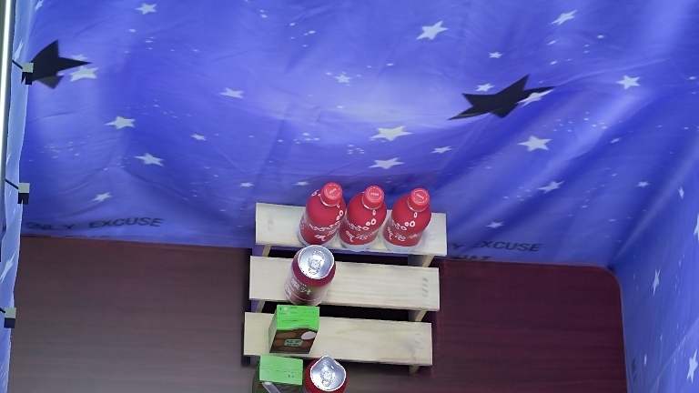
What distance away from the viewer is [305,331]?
3.104 meters

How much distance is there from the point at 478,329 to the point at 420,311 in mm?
146

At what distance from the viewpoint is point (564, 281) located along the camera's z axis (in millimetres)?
3379

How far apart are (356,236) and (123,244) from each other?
0.414m

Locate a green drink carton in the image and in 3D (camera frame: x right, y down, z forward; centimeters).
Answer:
(298, 330), at (-7.7, 20.1, 309.9)

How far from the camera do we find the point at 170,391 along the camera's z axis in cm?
318.6

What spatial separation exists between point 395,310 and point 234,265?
10.54 inches

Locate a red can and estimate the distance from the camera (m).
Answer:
(307, 269), 3.062 m

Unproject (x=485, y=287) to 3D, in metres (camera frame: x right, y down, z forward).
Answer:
(0.221, 0.147, 3.351)

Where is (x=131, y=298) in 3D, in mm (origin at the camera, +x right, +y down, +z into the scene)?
(-342, 160, 3237)

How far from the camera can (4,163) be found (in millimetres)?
2103

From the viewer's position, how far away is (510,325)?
3.331 m

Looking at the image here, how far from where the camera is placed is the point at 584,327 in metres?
3.352

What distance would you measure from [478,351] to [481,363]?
0.020 meters

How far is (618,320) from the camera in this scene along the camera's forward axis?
336.7 centimetres

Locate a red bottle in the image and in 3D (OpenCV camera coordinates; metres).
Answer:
(404,224), at (0.081, 0.041, 3.051)

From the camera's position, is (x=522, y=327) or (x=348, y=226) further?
(x=522, y=327)

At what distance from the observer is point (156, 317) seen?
10.600 feet

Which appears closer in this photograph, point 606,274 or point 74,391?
point 74,391
